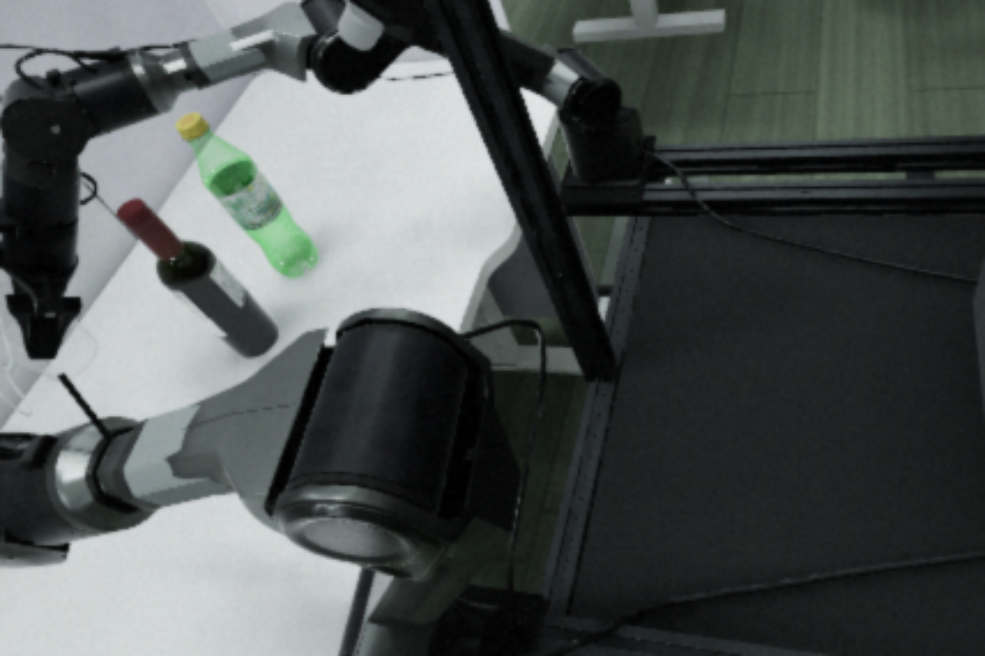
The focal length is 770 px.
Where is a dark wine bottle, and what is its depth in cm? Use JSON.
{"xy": [194, 258], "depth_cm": 83.2}
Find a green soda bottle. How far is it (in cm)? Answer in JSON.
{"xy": [281, 240], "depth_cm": 97.0}
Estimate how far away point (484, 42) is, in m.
0.508
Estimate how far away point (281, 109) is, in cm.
128.1
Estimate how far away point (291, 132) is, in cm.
123.3
